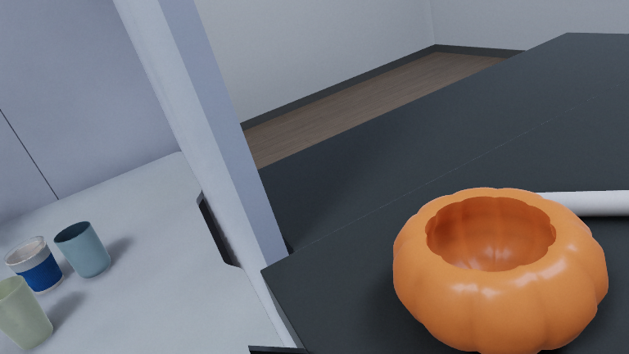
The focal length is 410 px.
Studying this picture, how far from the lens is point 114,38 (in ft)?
4.050

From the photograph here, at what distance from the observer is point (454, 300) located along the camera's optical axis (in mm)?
156

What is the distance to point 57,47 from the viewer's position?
3.874ft

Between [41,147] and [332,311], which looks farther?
[41,147]

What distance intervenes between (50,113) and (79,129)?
89 millimetres

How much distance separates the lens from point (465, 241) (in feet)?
0.708

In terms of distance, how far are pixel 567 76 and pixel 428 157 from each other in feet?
0.622

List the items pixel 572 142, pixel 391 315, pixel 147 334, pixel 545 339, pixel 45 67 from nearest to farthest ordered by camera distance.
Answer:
pixel 545 339 → pixel 391 315 → pixel 572 142 → pixel 147 334 → pixel 45 67

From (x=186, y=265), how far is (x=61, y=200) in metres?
0.759

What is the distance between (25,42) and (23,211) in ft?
1.669

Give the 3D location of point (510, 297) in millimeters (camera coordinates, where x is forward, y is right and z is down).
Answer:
(147, 70, 43)

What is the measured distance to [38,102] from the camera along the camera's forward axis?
1.203m

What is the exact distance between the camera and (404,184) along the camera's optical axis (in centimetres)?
31.1

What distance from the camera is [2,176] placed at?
1.223m

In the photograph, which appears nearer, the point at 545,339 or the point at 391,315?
the point at 545,339

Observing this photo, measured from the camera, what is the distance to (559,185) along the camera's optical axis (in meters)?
0.261

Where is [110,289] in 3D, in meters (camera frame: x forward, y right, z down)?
(0.794, -0.396, 0.218)
